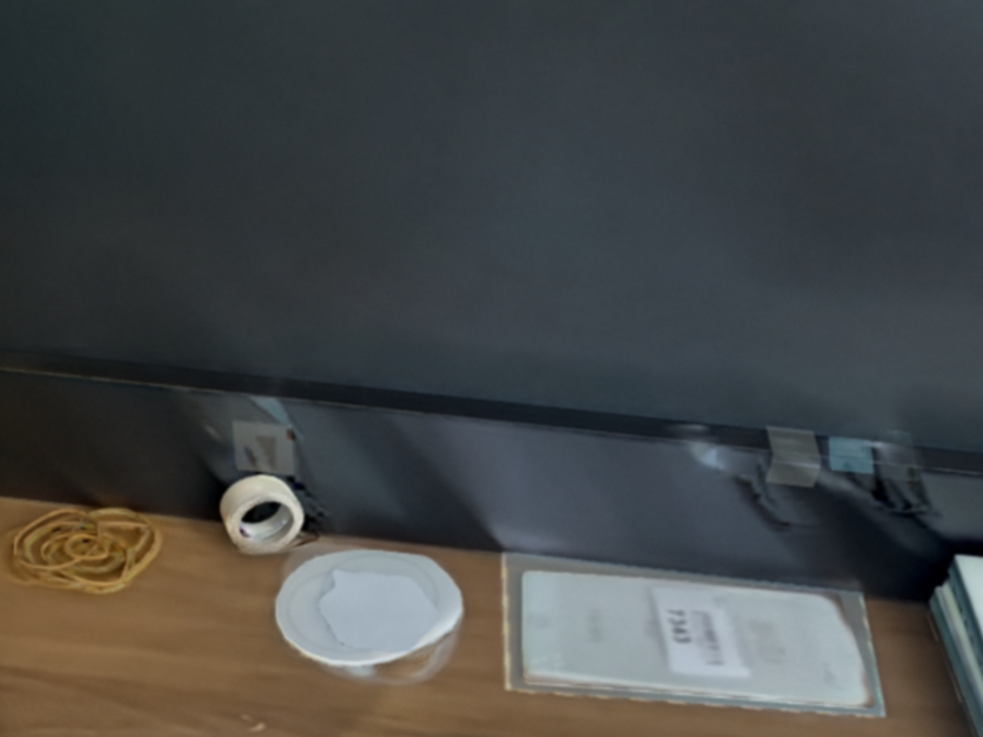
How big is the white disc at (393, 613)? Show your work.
Real span ≈ 4.8 cm
Edges: (318, 606), (438, 618)
Span in the image = √((438 − 318)² + (618 − 606)²) = 121 px
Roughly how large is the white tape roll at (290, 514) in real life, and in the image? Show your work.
Real span ≈ 3.3 cm
Edges: (244, 478), (279, 548)
Span in the image = √((279 − 244)² + (548 − 478)²) = 78 px
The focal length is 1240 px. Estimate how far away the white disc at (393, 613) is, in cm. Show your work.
Distance = focal length × real span / span in the image = 1240 × 4.8 / 121 = 49.2 cm
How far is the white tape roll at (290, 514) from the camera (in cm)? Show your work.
Distance = focal length × real span / span in the image = 1240 × 3.3 / 78 = 52.5 cm
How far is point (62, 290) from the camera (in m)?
0.51
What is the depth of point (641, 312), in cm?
48.6
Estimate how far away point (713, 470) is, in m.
0.49
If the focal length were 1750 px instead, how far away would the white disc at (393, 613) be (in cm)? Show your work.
Distance = focal length × real span / span in the image = 1750 × 4.8 / 121 = 69.4 cm
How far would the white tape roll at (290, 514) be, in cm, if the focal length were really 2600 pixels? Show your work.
Distance = focal length × real span / span in the image = 2600 × 3.3 / 78 = 110.0 cm
